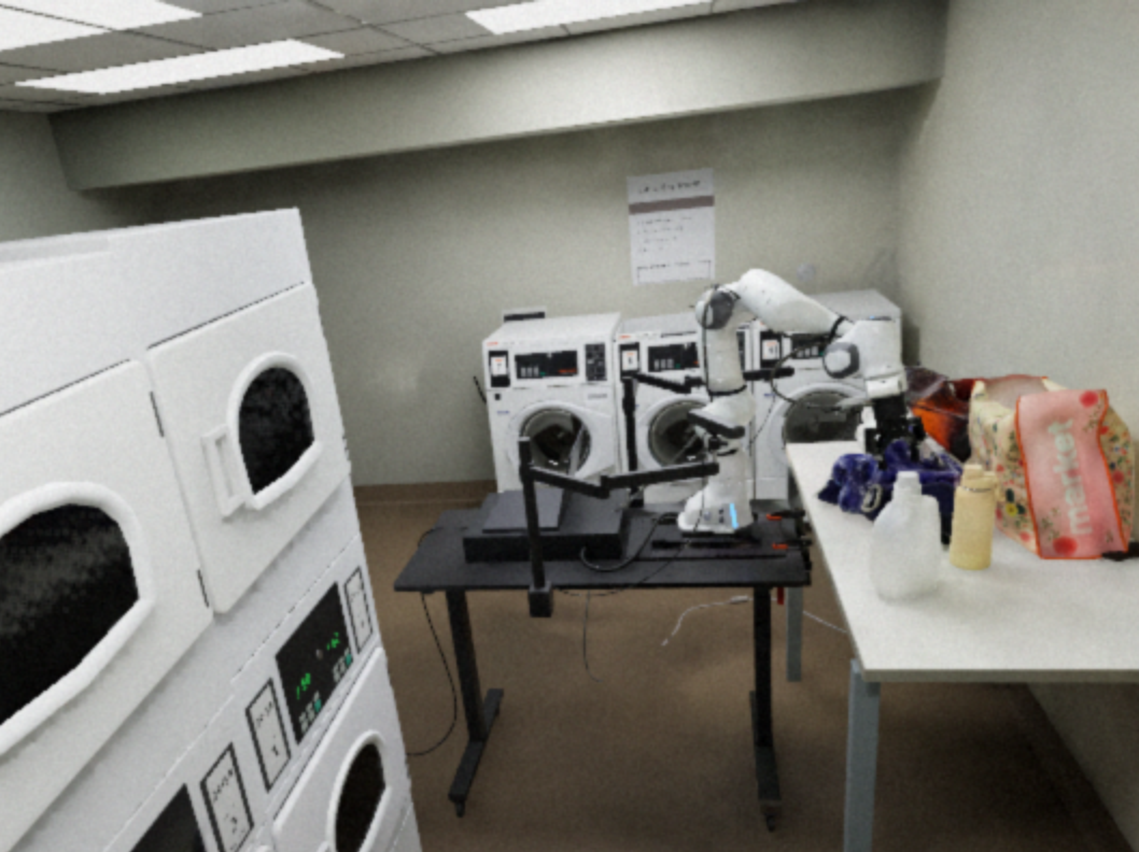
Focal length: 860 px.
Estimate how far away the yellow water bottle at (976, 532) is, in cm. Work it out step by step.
True size ≈ 24.2 cm
Edges: (973, 569), (981, 473)
Size in pixels = √((981 - 973)² + (569 - 473)²) = 96 px
Distance from the camera = focal length × true size / size in pixels = 860 × 24.2 / 96 = 216.8 cm
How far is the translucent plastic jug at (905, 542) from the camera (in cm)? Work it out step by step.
True size ≈ 26.3 cm
Edges: (905, 488), (905, 597)
Size in pixels = 597 - 488 = 109 px
Distance from the camera = focal length × true size / size in pixels = 860 × 26.3 / 109 = 207.5 cm
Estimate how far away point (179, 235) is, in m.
1.435
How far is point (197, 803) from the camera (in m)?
1.416
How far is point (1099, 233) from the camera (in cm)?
233.9
